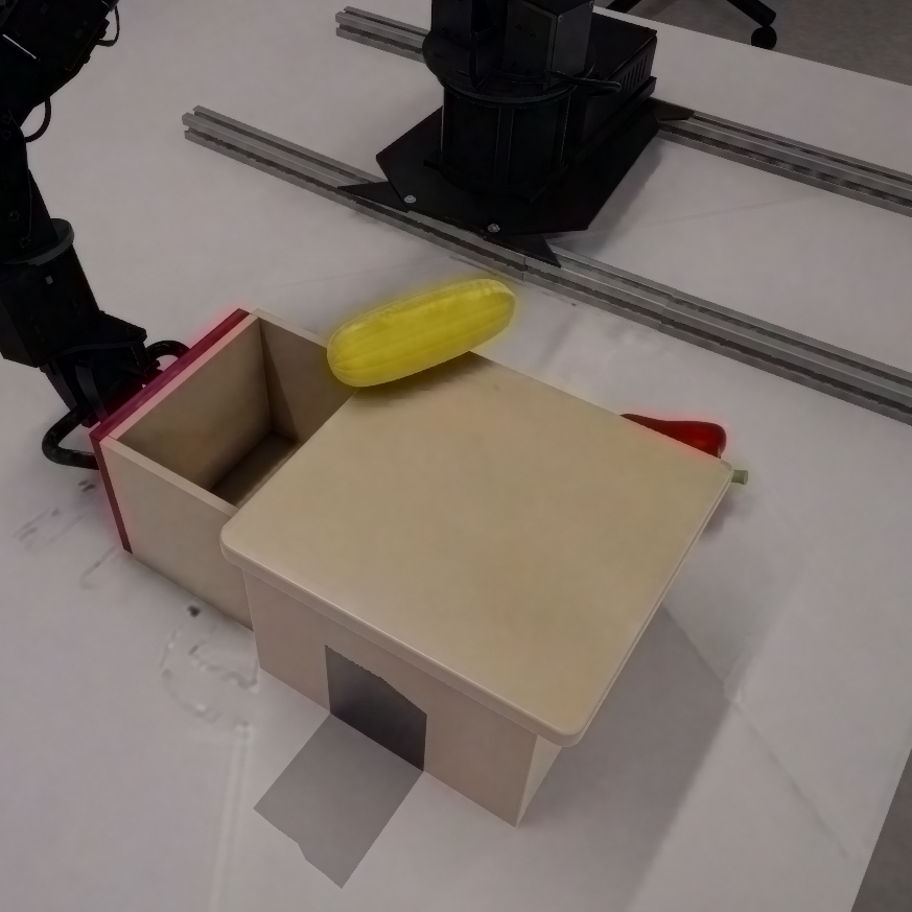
Could you tell me the width of the yellow vegetable?
Answer:
3.2 cm
Figure out the length of the yellow vegetable.
Answer:
9.2 cm
depth of the wooden drawer box at (x=545, y=561)
Answer:
38.6 cm
I'm curious how wide the wooden drawer box at (x=545, y=561) is.
Answer:
15.6 cm
